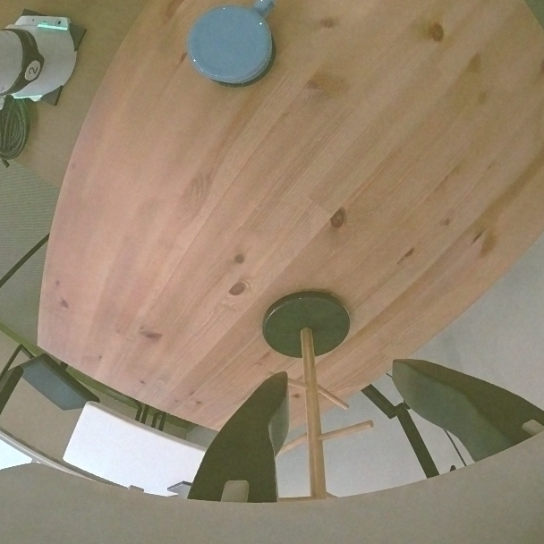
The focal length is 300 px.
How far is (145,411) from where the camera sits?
1.294 meters

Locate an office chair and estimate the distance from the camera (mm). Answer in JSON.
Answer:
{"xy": [49, 377], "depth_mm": 1161}

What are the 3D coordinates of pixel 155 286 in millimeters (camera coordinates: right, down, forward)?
(-198, 26, 475)

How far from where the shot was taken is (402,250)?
433 mm

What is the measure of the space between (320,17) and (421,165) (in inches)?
9.36

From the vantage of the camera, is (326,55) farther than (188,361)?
No

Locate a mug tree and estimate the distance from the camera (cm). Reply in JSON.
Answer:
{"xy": [323, 327], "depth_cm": 50.2}

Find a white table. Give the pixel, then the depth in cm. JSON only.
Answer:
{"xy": [149, 464], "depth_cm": 100.7}

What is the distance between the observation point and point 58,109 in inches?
16.90

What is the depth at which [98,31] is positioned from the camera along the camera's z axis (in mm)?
348

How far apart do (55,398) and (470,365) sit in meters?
1.987

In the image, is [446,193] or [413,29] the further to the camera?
[446,193]

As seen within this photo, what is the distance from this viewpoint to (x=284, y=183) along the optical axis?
1.235 feet

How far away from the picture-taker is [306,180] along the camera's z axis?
373mm

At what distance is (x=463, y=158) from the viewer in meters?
0.343

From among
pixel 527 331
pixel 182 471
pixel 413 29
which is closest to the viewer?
pixel 413 29

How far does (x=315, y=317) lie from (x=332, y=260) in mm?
104

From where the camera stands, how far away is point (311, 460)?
0.314m

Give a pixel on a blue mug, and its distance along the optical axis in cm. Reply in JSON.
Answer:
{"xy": [231, 47], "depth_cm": 21.6}

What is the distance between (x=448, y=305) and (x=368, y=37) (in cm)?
48.1

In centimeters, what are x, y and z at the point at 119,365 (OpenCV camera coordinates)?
(-36.0, 22.3, 61.2)
